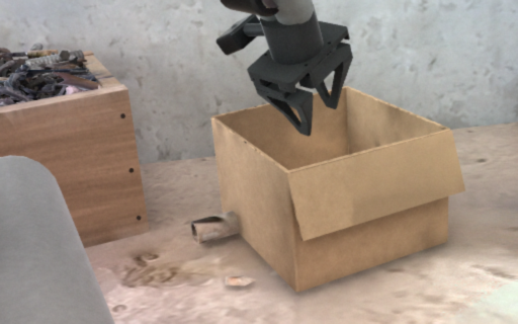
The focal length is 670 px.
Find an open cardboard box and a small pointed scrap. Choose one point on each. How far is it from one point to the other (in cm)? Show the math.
Open cardboard box: at (356, 211), depth ≈ 67.6 cm
Small pointed scrap: at (241, 281), depth ≈ 72.4 cm
Gap across the image ≈ 14.2 cm
Depth gap = 72.4 - 67.6 = 4.8 cm
Total distance = sqrt(gap across the image^2 + depth gap^2) = sqrt(14.2^2 + 4.8^2) = 15.0 cm
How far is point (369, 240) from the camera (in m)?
0.722
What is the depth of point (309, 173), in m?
0.659
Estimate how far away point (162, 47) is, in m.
1.008
